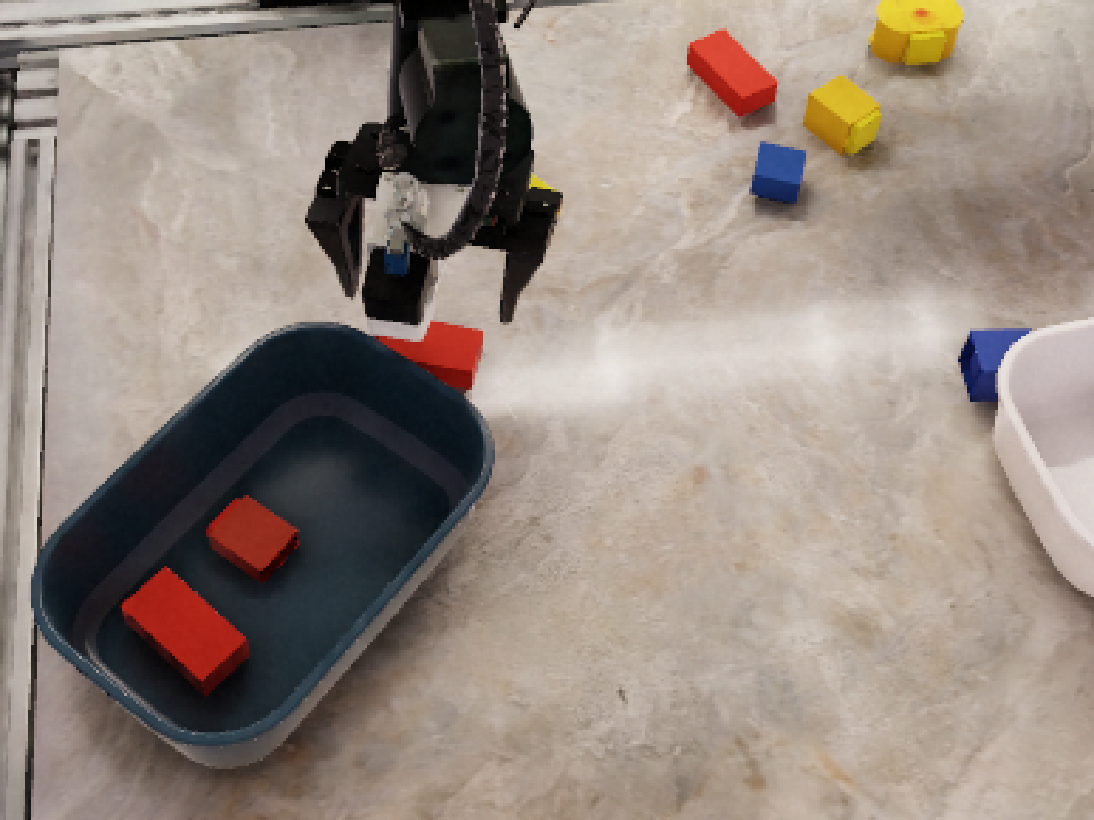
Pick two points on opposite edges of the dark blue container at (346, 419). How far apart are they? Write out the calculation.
Actual size ≈ 24.7 cm
Edges: (113, 700), (409, 361)
Size in the image = √((409 − 113)² + (700 − 361)²) = 450 px
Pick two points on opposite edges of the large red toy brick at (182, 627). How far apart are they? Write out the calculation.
Actual size ≈ 6.7 cm
Edges: (140, 588), (231, 672)
Size in the image = √((231 − 140)² + (672 − 588)²) = 124 px
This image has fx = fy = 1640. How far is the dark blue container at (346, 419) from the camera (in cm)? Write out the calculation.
Depth = focal length × actual size ÷ size in the image = 1640 × 24.7 ÷ 450 = 90.0 cm
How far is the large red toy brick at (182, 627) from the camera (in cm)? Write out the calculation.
Depth = focal length × actual size ÷ size in the image = 1640 × 6.7 ÷ 124 = 88.6 cm
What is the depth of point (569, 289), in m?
1.06
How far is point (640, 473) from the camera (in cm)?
97.0
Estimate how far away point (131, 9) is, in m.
1.22
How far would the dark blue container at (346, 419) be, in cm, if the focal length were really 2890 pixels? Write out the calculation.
Depth = focal length × actual size ÷ size in the image = 2890 × 24.7 ÷ 450 = 158.6 cm
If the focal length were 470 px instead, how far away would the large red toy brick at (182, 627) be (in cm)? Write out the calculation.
Depth = focal length × actual size ÷ size in the image = 470 × 6.7 ÷ 124 = 25.4 cm
